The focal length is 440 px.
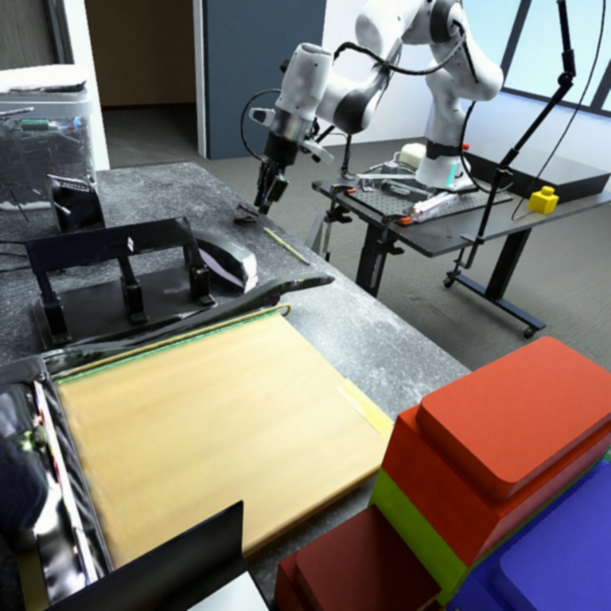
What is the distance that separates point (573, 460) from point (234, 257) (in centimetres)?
58.3

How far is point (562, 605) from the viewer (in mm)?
276

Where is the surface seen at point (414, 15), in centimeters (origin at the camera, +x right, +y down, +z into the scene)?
(26.0, -69.0, 103.9)

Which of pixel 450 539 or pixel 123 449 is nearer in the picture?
pixel 450 539

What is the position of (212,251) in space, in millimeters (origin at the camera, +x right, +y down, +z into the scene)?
(-167, -98, 788)

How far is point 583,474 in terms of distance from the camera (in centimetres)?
39.9

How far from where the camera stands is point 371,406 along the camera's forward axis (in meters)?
0.53

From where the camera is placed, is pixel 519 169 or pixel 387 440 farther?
pixel 519 169

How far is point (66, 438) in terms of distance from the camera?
43.3 cm

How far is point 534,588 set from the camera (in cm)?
28.3

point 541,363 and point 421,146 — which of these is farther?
point 421,146

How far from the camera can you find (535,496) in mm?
303

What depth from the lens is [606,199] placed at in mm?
1803

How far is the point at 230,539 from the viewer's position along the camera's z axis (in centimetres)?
32.2

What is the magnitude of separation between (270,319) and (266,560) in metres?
0.32

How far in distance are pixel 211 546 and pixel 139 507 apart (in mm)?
125

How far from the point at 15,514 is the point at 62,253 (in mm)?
373

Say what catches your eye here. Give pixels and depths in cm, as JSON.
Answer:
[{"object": "black hole punch", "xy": [137, 298], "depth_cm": 66.3}, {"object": "red toy brick", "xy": [460, 429], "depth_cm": 30.2}]
